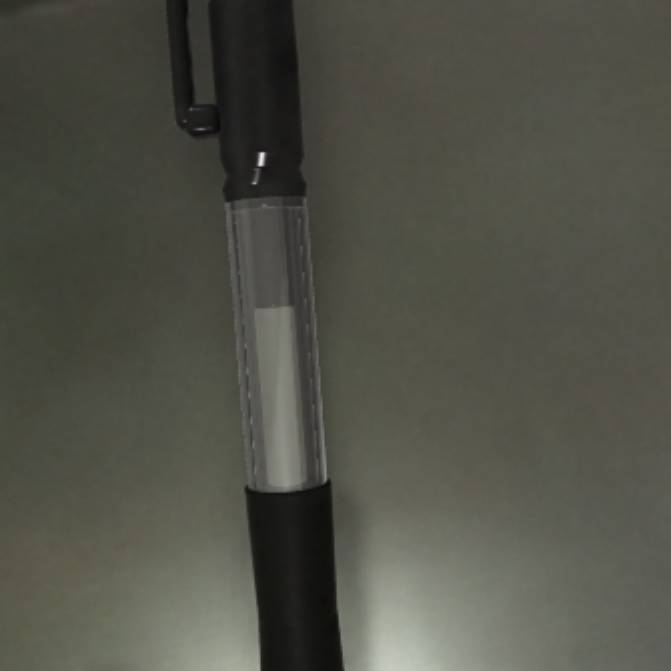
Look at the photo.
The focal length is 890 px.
[request] the depth at the pen at x=261, y=167?
[reply] approximately 0.113 metres
[request] Please verify whether the lens is less than 0.3 metres from the point at x=9, y=11. (Y/N)
[reply] Y
[request] How far away from the viewer does the point at x=13, y=169 sit?
[reply] approximately 0.125 metres
[request] What's the z-distance of the point at x=109, y=487 from the camera?
[reply] approximately 0.128 metres
[request] distance from camera to the point at x=319, y=101?
[reply] approximately 0.125 metres
[request] Find the depth of the point at x=91, y=383.
[reply] approximately 0.127 metres
[request] So how far away from us is the point at x=469, y=471 in this picture?
[reply] approximately 0.129 metres
[request] For the log: distance between the pen at x=261, y=167 and the point at x=469, y=471?
[reply] approximately 0.053 metres
